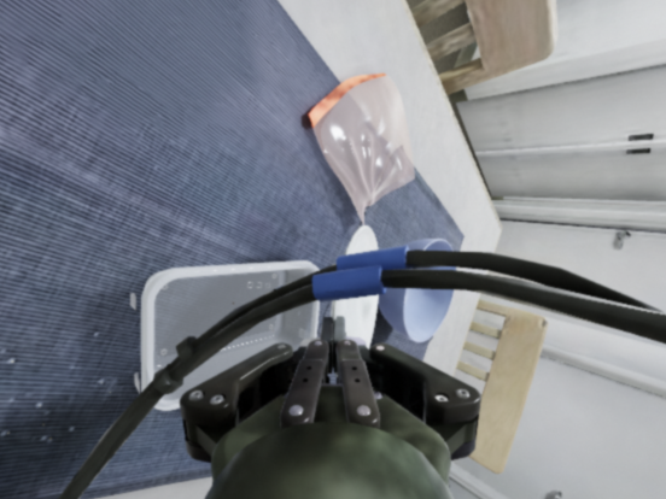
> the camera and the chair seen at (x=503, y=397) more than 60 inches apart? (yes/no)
No
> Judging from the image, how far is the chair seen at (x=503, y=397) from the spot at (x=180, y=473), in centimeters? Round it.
82 centimeters
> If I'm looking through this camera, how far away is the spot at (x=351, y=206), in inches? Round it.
15 inches
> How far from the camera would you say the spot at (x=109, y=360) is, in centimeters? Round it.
23 centimeters
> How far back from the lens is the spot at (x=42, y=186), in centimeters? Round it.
19 centimeters
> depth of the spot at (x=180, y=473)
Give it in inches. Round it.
11 inches
